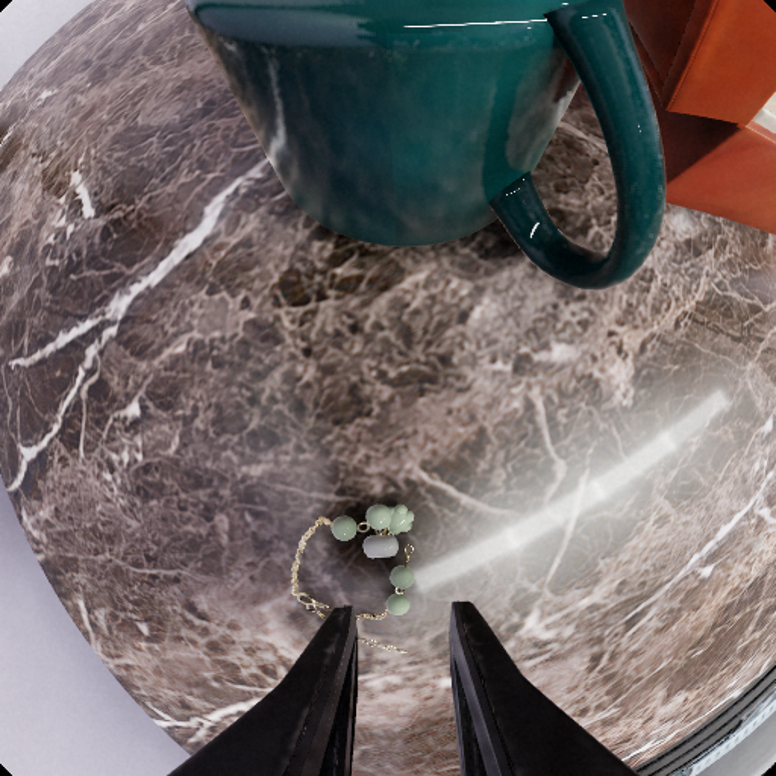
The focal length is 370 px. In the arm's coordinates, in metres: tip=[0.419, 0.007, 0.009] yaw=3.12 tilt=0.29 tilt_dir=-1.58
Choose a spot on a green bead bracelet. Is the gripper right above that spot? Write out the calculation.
Green bead bracelet: pixel (381, 514)
Going straight down, the gripper lands at: (402, 585)
Gap right in the picture ≈ -0.006 m
Gap up in the picture ≈ 0.025 m
Picture right, in the arm's axes = (cos(yaw), sin(yaw)) = (cos(3.12), sin(3.12)) = (-1.000, 0.022)
Picture up, in the arm's axes = (-sin(yaw), cos(yaw)) = (-0.022, -1.000)
Move = gap right × picture right + gap up × picture up = -0.006 × (-1.000, 0.022) + 0.025 × (-0.022, -1.000) = (0.005, -0.025) m
New position = tip + move = (0.419, 0.007) + (0.005, -0.025) = (0.424, -0.018) m
Length of the move = √(0.005² + (-0.025)²) = 0.025 m
Lined up (within 0.02 m)? 0.025 ≥ 0.02, so no
